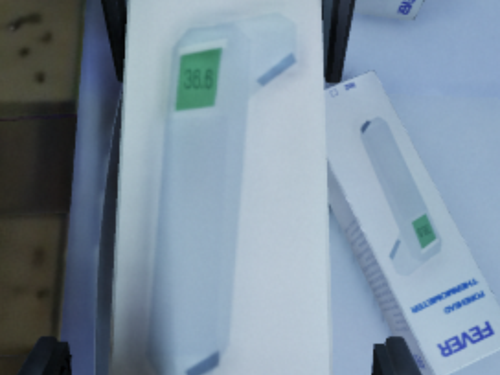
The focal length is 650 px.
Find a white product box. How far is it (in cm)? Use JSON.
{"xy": [407, 250], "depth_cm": 32.6}
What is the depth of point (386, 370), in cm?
12.3
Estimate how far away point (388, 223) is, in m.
0.330
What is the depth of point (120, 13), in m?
0.154
